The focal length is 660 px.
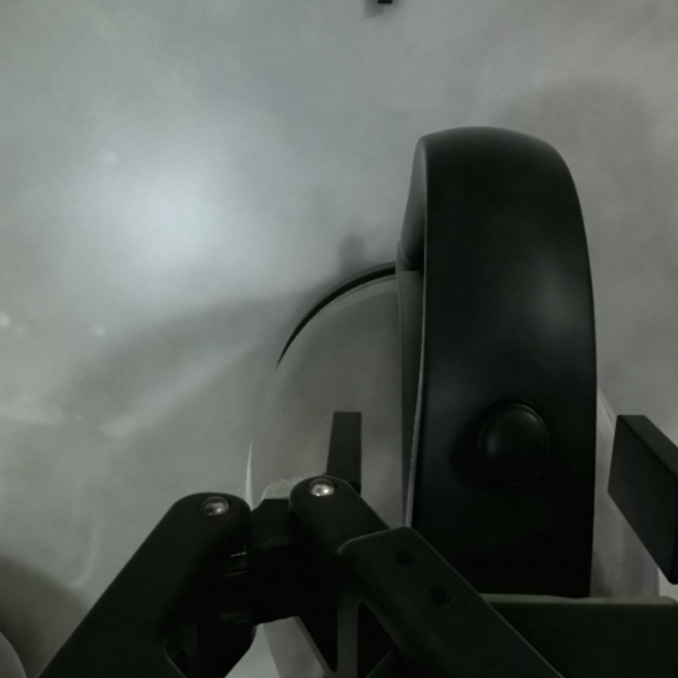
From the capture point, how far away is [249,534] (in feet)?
0.38

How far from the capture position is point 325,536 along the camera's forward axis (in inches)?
4.10

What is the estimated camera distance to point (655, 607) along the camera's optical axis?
91 mm

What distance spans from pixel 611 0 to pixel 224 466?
313 millimetres

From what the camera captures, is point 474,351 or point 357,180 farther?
point 357,180

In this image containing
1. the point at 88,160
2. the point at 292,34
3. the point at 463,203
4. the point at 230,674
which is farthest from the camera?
the point at 230,674

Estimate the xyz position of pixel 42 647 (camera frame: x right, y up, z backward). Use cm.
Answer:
(-18.9, -19.7, -42.6)

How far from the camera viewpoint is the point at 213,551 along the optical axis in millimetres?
103

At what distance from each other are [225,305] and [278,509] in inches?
9.58

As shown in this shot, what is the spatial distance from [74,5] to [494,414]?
30.2cm

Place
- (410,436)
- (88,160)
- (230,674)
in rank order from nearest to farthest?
1. (410,436)
2. (88,160)
3. (230,674)

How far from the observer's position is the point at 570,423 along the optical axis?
132mm

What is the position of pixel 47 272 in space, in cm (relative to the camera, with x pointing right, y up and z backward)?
(-15.5, 3.5, -35.6)

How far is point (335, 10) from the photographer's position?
31.4cm

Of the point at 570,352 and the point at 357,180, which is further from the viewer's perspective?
the point at 357,180

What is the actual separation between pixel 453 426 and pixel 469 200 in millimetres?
48

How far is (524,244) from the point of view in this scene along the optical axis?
133mm

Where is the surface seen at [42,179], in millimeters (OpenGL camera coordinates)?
(-151, 81, -343)

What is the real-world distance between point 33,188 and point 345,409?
23.2cm

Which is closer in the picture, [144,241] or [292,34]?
[292,34]

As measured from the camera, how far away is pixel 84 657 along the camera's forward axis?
8.0cm

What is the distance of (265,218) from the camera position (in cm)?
34.3

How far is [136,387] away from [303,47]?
201 mm
